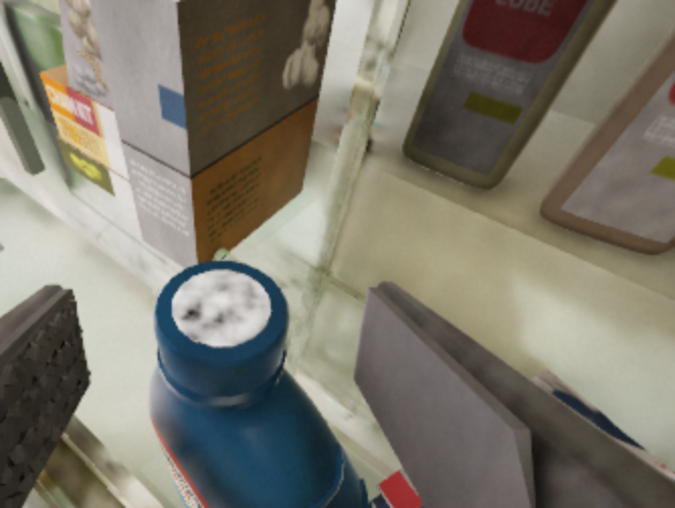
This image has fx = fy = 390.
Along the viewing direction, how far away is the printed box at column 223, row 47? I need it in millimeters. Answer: Around 294 millimeters.
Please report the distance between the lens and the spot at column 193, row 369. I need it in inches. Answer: The spot at column 193, row 369 sits about 3.5 inches away.
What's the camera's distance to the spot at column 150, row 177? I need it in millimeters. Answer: The spot at column 150, row 177 sits about 339 millimeters away.
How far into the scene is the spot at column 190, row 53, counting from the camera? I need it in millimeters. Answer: Maybe 267 millimeters.
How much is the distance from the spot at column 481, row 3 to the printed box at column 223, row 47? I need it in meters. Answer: Approximately 0.224 meters.
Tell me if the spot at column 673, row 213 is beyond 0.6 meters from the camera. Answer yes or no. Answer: No.
